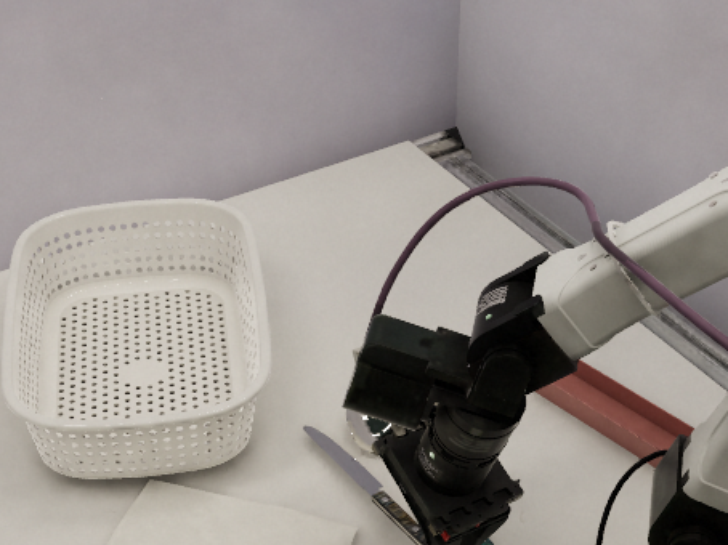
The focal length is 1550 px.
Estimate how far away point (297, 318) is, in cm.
157.5
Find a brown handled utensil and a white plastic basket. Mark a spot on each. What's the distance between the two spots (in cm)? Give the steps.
Brown handled utensil: at (358, 476), depth ≈ 135.9 cm
White plastic basket: at (40, 334), depth ≈ 155.3 cm
Offset in the image plane ≈ 33.4 cm
Depth offset = 155.3 - 135.9 = 19.4 cm
Total distance = √(offset in the image plane² + depth offset²) = √(33.4² + 19.4²) = 38.6 cm
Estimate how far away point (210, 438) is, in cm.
136.5
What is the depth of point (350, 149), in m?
1.820
